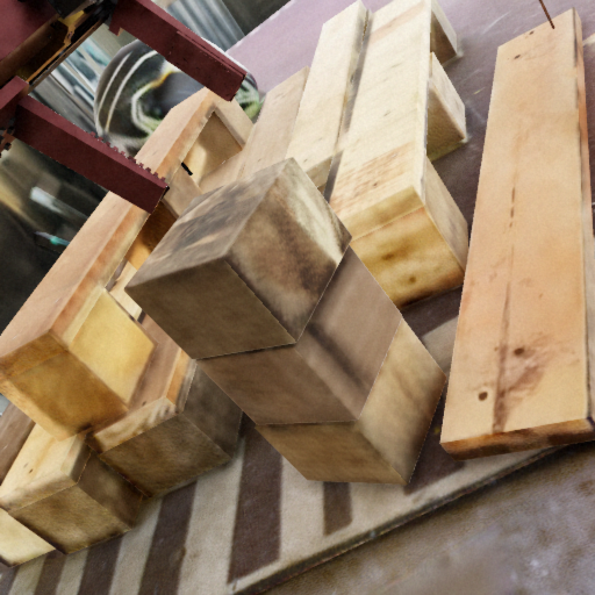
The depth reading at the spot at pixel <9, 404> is 0.696m.
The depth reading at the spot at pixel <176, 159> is 0.729m.
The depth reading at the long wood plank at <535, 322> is 0.421m.
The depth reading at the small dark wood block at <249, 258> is 0.340m.
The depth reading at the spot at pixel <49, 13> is 0.327m.
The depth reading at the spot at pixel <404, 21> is 0.817m.
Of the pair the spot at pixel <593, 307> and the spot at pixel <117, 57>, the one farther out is the spot at pixel <117, 57>.
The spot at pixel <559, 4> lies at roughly 0.815m from the camera.
